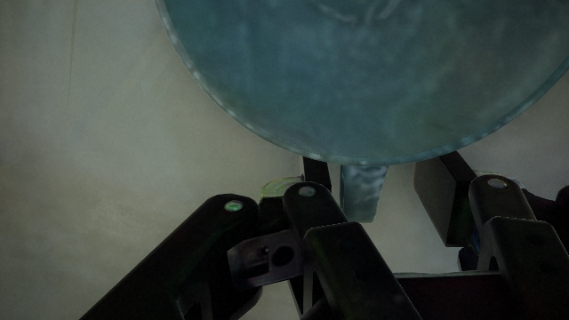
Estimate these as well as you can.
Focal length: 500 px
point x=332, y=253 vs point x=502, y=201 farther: point x=502, y=201
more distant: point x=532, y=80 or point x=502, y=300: point x=532, y=80
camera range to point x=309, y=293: 10 centimetres
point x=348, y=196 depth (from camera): 14 centimetres
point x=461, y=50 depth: 14 centimetres
